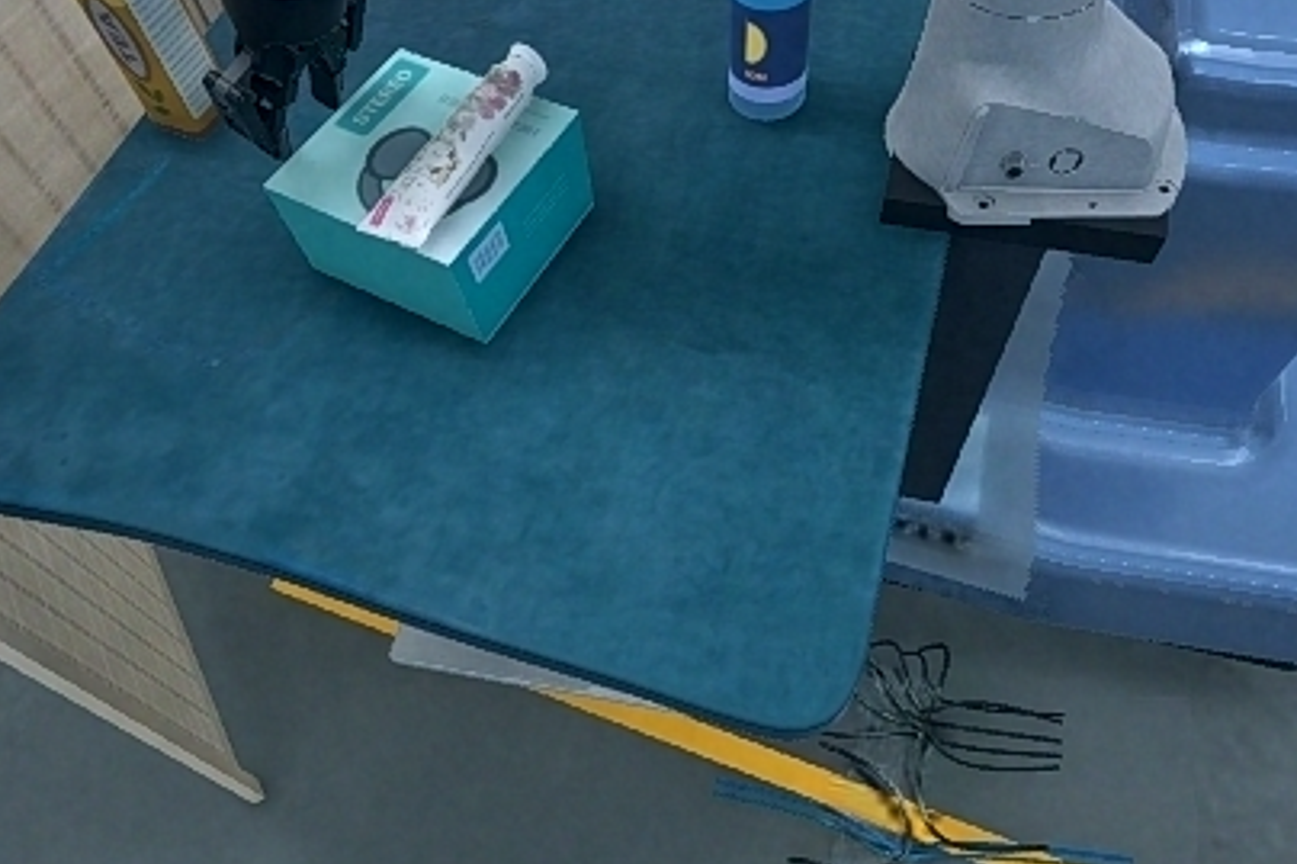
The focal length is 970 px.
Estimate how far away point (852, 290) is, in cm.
72.4
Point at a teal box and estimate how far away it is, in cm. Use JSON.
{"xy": [483, 229], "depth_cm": 65.6}
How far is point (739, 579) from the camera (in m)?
0.620
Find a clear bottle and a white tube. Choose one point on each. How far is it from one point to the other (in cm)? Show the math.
Clear bottle: at (775, 81), depth ~ 77.7 cm
White tube: at (415, 213), depth ~ 64.2 cm
Gap in the image plane ~ 29.4 cm
Depth gap = 77.7 - 64.2 = 13.5 cm
Straight-line distance = sqrt(gap in the image plane**2 + depth gap**2) = sqrt(29.4**2 + 13.5**2) = 32.4 cm
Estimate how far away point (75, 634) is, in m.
1.013
